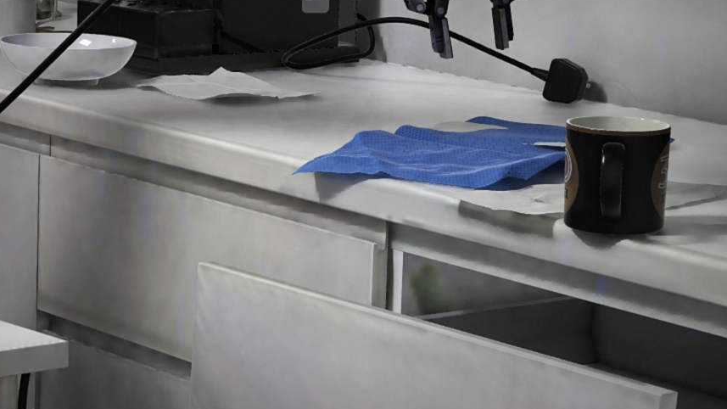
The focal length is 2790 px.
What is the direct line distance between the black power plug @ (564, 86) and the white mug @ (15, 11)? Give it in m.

0.76 m or so.

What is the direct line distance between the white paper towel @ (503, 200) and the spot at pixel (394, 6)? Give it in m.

1.03 m or so.

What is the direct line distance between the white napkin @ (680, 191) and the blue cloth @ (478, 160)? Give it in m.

0.22 m or so.

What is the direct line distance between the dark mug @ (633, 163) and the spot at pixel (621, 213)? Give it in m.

0.04 m or so.

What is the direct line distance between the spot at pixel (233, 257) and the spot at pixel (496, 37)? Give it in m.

0.47 m or so.

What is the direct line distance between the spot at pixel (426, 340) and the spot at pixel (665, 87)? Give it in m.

0.96 m or so.

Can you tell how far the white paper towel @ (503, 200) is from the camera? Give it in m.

Maybe 2.53 m.

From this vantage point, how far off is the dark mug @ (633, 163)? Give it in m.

2.37 m from the camera.

